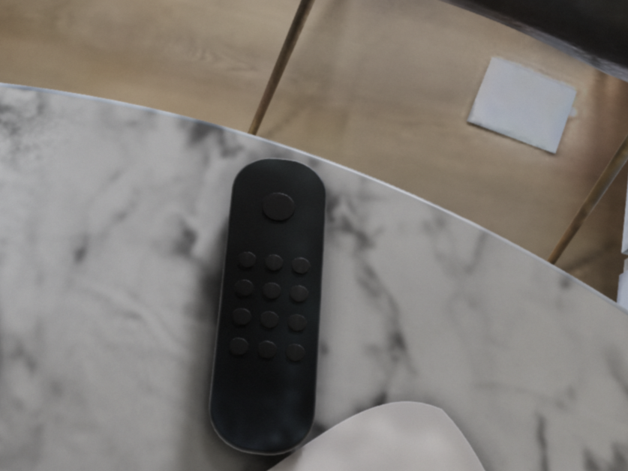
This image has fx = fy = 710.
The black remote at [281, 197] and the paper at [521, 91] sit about 102.2cm from each other.
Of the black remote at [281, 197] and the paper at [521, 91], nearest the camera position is the black remote.
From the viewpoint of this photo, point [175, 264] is 26.8cm away.
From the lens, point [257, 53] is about 116.5cm away.
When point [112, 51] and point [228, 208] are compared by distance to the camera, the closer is point [228, 208].
